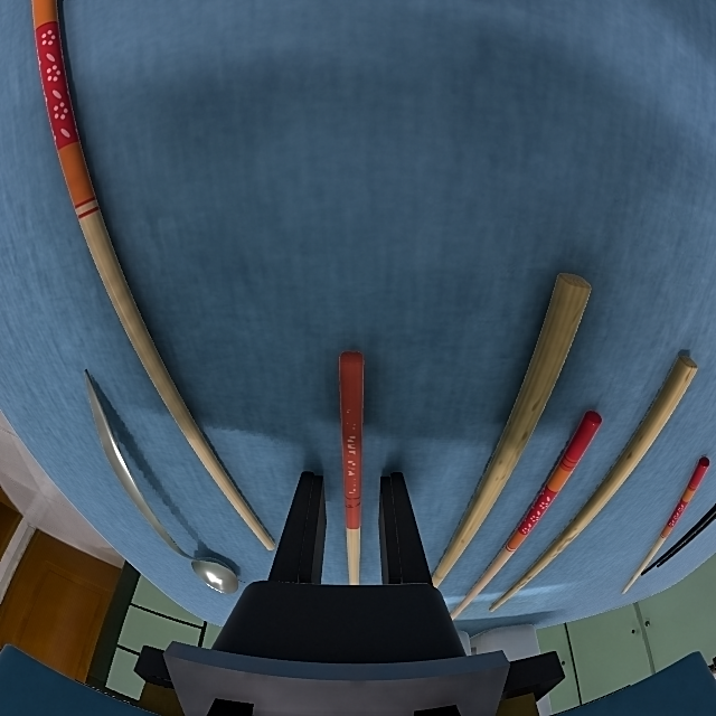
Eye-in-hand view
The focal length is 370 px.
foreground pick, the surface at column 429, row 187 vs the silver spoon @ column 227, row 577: The surface at column 429, row 187.
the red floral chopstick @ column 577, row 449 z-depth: 10 centimeters.
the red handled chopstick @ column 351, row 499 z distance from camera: 11 centimeters.
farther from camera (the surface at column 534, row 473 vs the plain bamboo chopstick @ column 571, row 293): The surface at column 534, row 473.
